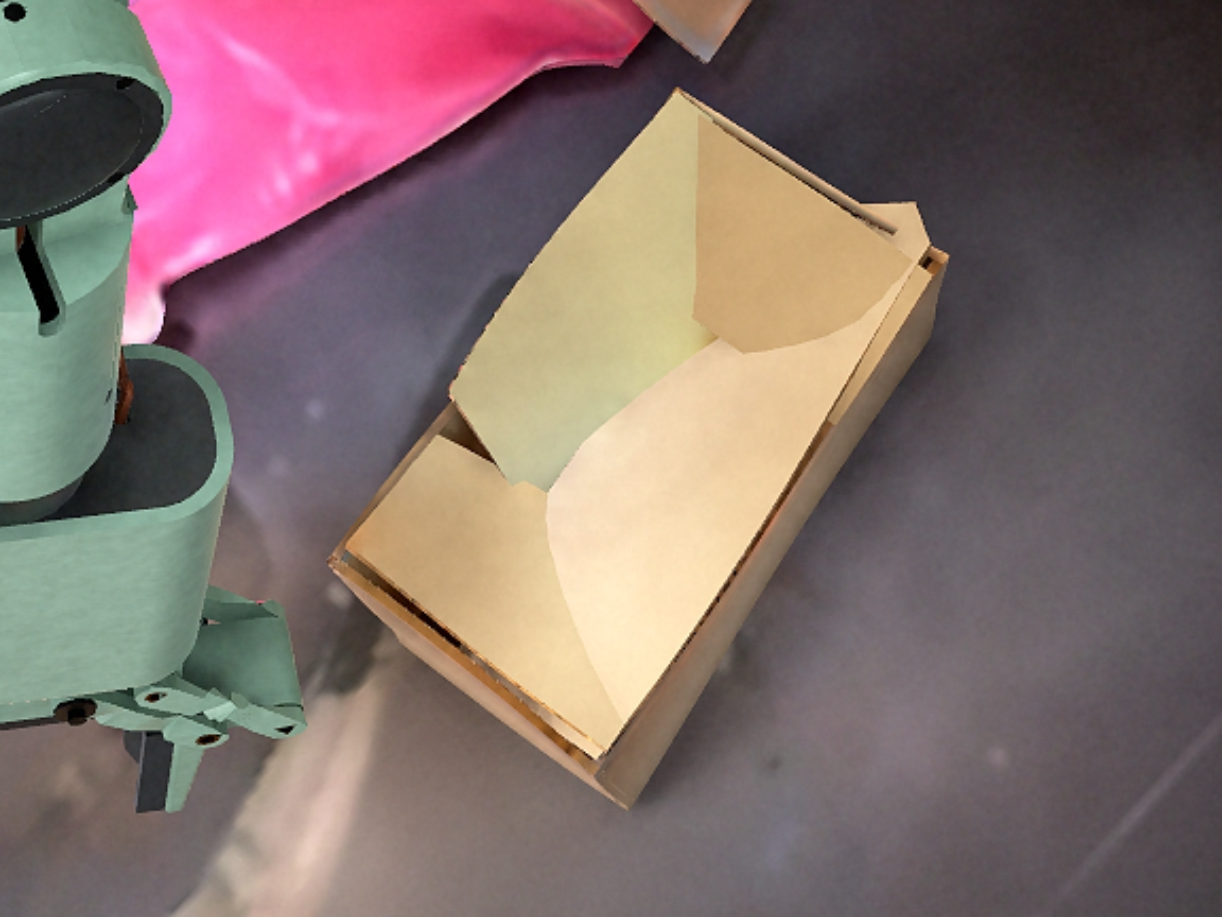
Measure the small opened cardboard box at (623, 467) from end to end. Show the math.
True span ≈ 17.3 cm
Edges: (471, 696), (816, 178)
Span in the image = √((816 − 471)² + (696 − 178)²) = 622 px
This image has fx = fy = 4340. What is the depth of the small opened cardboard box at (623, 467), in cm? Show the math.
Depth = focal length × true span ÷ span in the image = 4340 × 17.3 ÷ 622 = 120.7 cm
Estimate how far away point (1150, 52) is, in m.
1.327
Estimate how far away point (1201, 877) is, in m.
1.269
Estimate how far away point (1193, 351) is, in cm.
130.5
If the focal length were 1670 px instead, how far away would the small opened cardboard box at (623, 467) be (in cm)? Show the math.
Depth = focal length × true span ÷ span in the image = 1670 × 17.3 ÷ 622 = 46.4 cm
